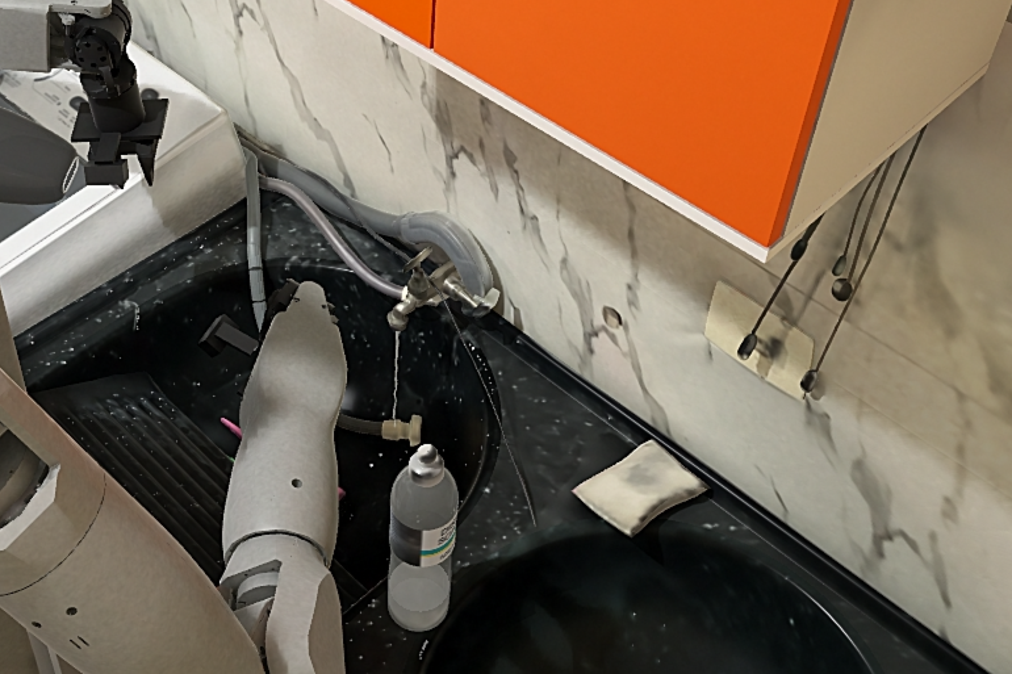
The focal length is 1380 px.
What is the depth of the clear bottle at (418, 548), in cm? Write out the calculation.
Actual size: about 6.1 cm
Opposite edges: (390, 547), (453, 550)
Apparent size = sqrt((453 - 390)^2 + (550 - 547)^2) = 63 px
Depth = focal length * actual size / apparent size = 1380 * 6.1 / 63 = 133.6 cm
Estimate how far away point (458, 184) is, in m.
1.639
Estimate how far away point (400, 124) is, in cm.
166.5
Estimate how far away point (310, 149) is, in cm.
183.8
